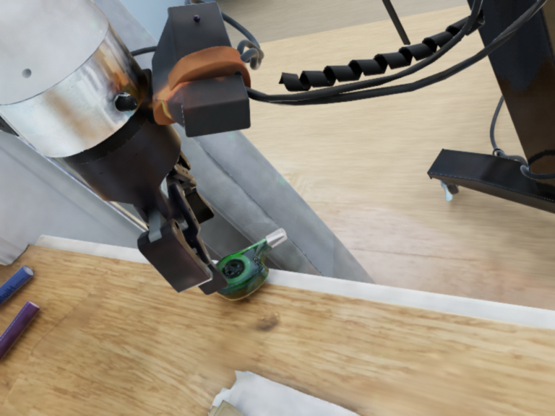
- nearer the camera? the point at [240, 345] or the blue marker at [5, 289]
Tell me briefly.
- The point at [240, 345], I think.
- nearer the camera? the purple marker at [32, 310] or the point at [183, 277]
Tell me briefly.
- The point at [183, 277], I think.
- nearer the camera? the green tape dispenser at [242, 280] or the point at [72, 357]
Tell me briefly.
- The green tape dispenser at [242, 280], I think.
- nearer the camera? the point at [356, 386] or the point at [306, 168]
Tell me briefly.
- The point at [356, 386], I think.
